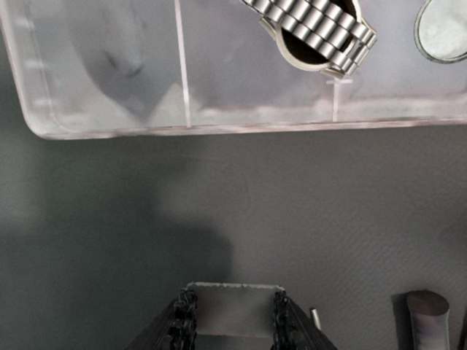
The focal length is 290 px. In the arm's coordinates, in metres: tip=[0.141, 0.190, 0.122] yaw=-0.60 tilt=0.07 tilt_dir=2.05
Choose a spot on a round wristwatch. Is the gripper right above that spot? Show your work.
Round wristwatch: pixel (317, 30)
Going straight down, the gripper lands at: (242, 240)
Gap right in the picture ≈ 0.021 m
Gap up in the picture ≈ 0.084 m
Picture right, in the arm's axes = (cos(yaw), sin(yaw)) = (cos(-0.60), sin(-0.60)) = (0.825, -0.565)
Picture up, in the arm's axes = (-sin(yaw), cos(yaw)) = (0.565, 0.825)
Move = gap right * picture right + gap up * picture up = 0.021 * (0.825, -0.565) + 0.084 * (0.565, 0.825) = (0.065, 0.057) m
New position = tip + move = (0.141, 0.190) + (0.065, 0.057) = (0.206, 0.247) m
Length of the move = sqrt(0.065^2 + 0.057^2) = 0.086 m
Lined up (within 0.02 m)? 0.086 >= 0.02, so no
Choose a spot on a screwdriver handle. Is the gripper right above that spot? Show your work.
Screwdriver handle: pixel (432, 327)
Going straight down, the gripper lands at: (242, 240)
Gap right in the picture ≈ 0.080 m
Gap up in the picture ≈ -0.025 m
Picture right, in the arm's axes = (cos(yaw), sin(yaw)) = (cos(-0.60), sin(-0.60)) = (0.825, -0.565)
Picture up, in the arm's axes = (-sin(yaw), cos(yaw)) = (0.565, 0.825)
Move = gap right * picture right + gap up * picture up = 0.080 * (0.825, -0.565) + (-0.025) * (0.565, 0.825) = (0.052, -0.066) m
New position = tip + move = (0.141, 0.190) + (0.052, -0.066) = (0.193, 0.124) m
Length of the move = sqrt(0.052^2 + (-0.066)^2) = 0.084 m
Lined up (within 0.02 m)? 0.084 >= 0.02, so no
